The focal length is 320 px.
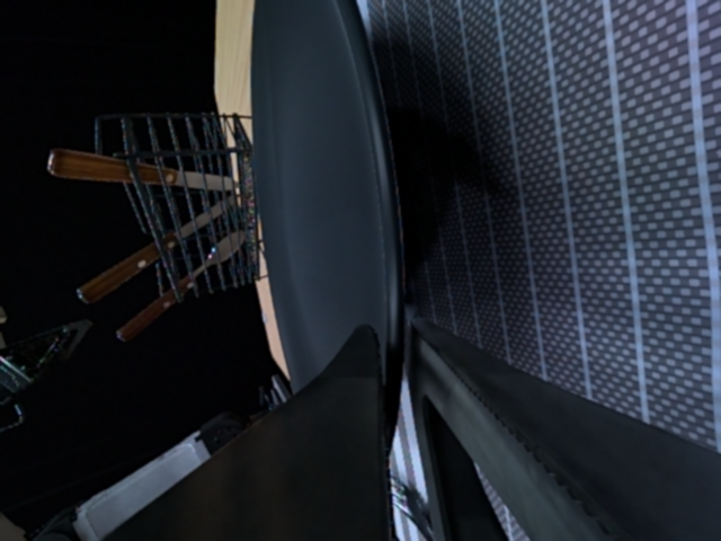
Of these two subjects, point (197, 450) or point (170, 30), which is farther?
point (170, 30)

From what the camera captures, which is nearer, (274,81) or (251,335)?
(274,81)

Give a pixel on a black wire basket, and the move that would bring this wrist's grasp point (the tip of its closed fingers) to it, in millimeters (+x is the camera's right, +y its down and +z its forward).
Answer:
(239,135), offset (-137, -162, 267)

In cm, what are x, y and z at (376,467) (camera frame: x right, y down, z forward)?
(0.1, 1.4, 2.4)

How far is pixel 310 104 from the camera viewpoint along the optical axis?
12.9cm

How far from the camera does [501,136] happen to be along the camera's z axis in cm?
9.5

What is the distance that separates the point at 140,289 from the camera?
144.9 centimetres

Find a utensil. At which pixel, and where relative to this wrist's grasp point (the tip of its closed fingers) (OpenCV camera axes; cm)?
(68,166), offset (-20.9, -9.0, 14.4)

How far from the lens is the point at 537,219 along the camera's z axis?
3.55 inches

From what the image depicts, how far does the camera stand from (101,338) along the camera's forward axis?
135.8 centimetres

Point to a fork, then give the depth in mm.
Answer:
(412,513), 202 mm

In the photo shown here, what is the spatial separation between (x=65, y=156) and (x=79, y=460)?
1694mm

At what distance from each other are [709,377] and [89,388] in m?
1.809

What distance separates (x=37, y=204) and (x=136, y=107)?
1.872ft

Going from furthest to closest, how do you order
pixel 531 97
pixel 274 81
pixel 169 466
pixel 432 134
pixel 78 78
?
pixel 78 78
pixel 169 466
pixel 274 81
pixel 432 134
pixel 531 97

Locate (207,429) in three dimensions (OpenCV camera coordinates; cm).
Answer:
(-27.0, 28.2, 57.1)

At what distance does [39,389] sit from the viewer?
1.295 metres

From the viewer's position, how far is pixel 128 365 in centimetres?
141.8

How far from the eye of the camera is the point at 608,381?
0.082 meters

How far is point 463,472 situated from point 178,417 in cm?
177.5
